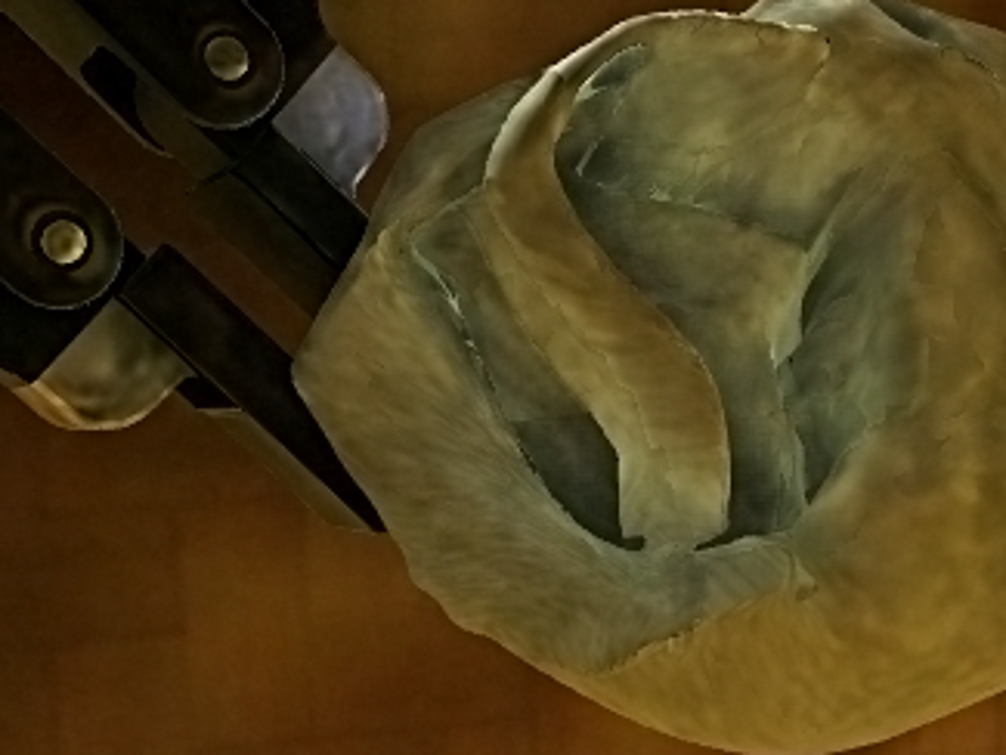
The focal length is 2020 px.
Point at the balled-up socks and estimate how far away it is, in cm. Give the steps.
Position in the image: (812, 409)
Opposite edges: (652, 15), (996, 692)
Apparent size = sqrt((996 - 652)^2 + (692 - 15)^2) = 759 px
Actual size: about 7.1 cm
Depth = focal length * actual size / apparent size = 2020 * 7.1 / 759 = 18.9 cm
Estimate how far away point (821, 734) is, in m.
0.194
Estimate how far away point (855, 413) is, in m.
0.191
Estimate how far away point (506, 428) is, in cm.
19.9
